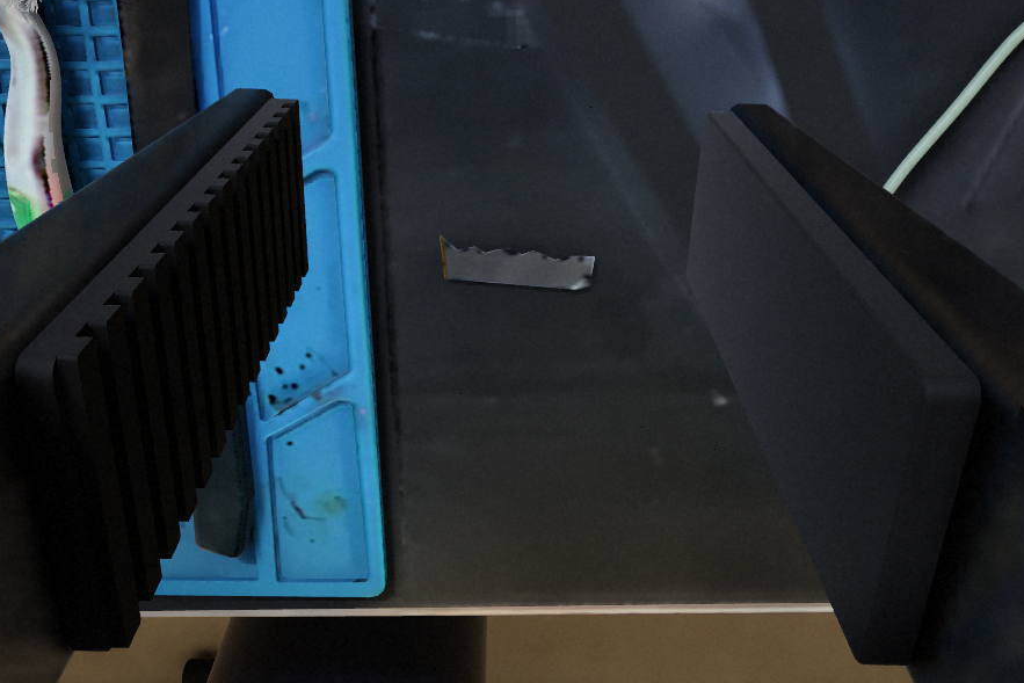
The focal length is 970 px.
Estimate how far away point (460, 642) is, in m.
0.610
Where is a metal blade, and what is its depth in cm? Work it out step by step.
Pixel: (470, 262)
Endpoints: (441, 257), (591, 277)
Size in pixels = √((591 - 441)² + (277 - 257)²) = 151 px
Physical size ≈ 4.0 cm
Distance = focal length × physical size / size in pixels = 970 × 4.0 / 151 = 25.7 cm
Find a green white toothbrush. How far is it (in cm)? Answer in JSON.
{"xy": [27, 30], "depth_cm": 22.2}
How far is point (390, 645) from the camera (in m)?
0.563
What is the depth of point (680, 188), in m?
0.251
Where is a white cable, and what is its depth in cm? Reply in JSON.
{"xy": [957, 103], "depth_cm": 23.7}
